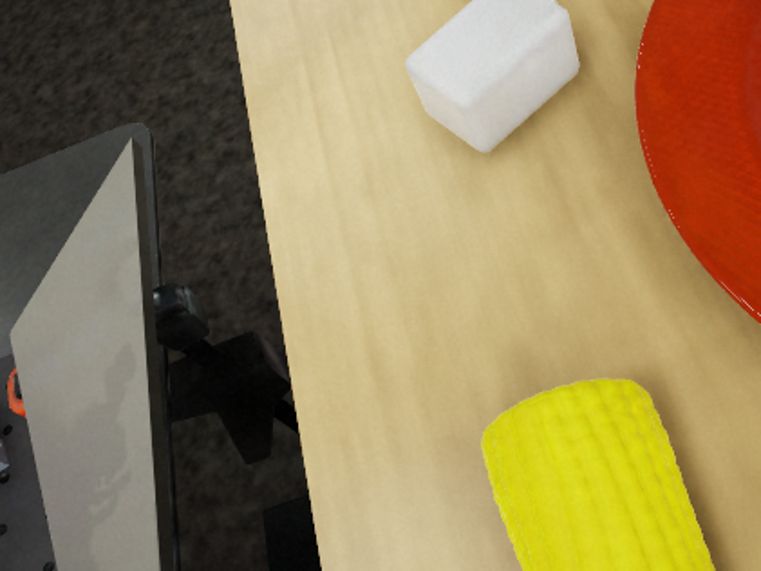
Is the small white block at pixel 508,84's width under 10 cm?
yes

